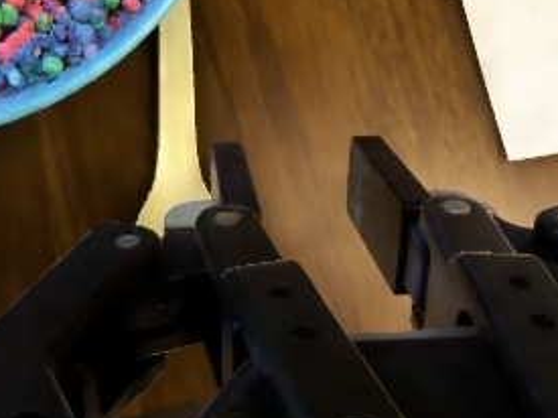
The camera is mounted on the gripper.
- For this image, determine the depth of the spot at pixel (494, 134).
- 10.0 inches
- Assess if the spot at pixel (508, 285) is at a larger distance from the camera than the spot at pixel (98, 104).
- no
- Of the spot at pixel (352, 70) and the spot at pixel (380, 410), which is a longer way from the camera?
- the spot at pixel (352, 70)
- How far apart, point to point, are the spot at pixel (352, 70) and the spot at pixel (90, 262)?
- 6.2 inches
